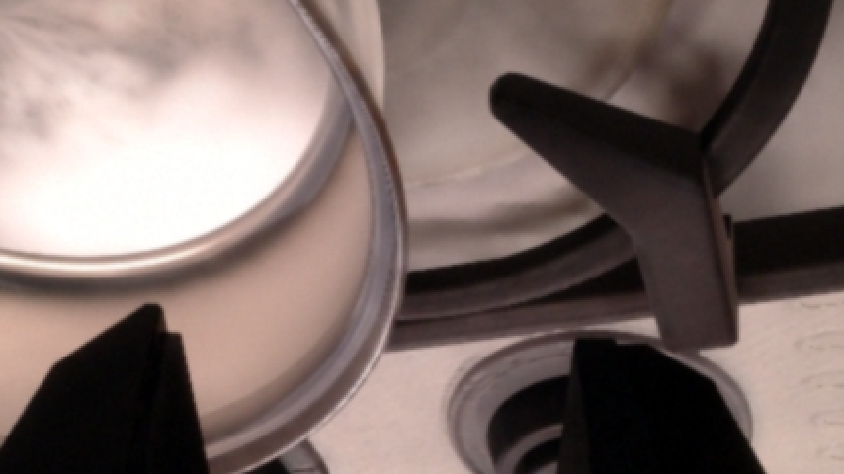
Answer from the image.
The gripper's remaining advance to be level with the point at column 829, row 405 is 5.8 cm.
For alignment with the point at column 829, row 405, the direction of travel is right.
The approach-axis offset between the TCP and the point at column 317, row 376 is 1.9 cm.
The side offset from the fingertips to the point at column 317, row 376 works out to 0.7 cm to the left.
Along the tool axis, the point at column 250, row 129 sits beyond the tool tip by 4.7 cm.
